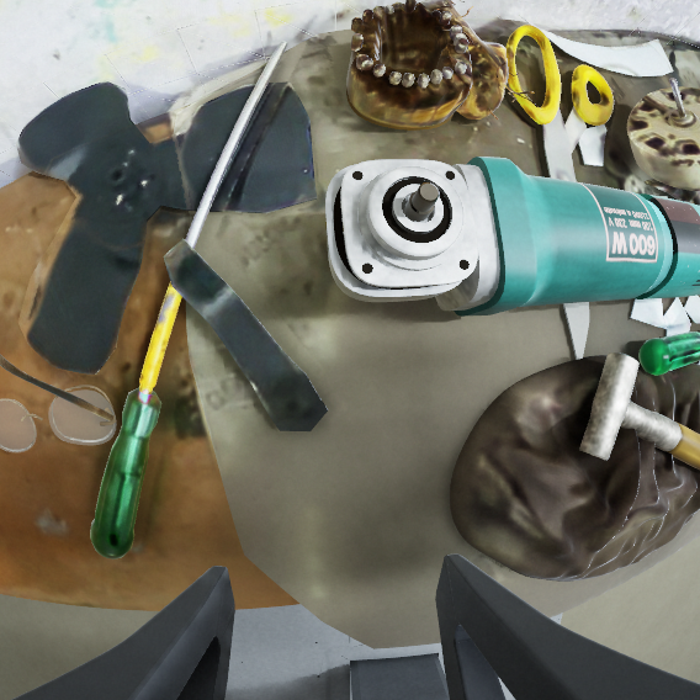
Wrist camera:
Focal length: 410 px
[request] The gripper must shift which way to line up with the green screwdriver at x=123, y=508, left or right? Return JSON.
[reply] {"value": "left"}
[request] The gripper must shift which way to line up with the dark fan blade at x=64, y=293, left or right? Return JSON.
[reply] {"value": "left"}
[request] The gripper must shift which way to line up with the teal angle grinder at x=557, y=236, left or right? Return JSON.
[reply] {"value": "right"}
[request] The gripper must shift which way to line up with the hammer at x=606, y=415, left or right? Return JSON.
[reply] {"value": "right"}
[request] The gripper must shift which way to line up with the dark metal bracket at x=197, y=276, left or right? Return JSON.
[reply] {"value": "left"}
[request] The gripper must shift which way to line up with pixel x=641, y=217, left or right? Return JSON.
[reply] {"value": "right"}
